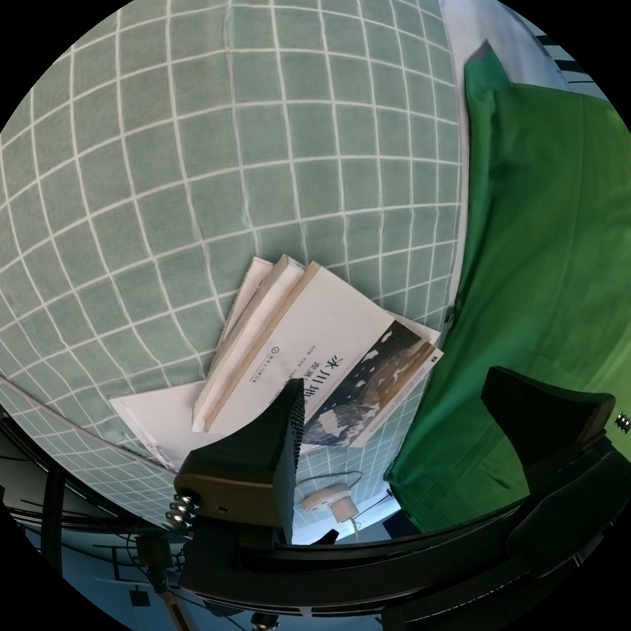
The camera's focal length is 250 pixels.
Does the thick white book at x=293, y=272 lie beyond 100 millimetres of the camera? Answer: Yes.
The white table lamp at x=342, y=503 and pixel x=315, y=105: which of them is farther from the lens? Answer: The white table lamp at x=342, y=503 is more distant.
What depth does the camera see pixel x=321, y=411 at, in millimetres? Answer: It's roughly 263 millimetres from the lens.
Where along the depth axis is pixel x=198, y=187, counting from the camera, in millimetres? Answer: About 144 millimetres.
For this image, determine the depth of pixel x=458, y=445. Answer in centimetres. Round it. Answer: Roughly 39 centimetres from the viewpoint.
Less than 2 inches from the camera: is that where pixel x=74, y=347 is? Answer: No.
